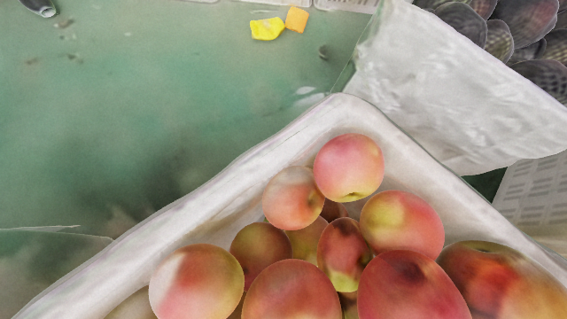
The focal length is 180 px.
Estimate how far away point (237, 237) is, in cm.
20.9
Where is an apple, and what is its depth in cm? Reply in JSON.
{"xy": [400, 210], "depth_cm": 16.2}
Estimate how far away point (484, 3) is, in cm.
32.6
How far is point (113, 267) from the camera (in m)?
0.120
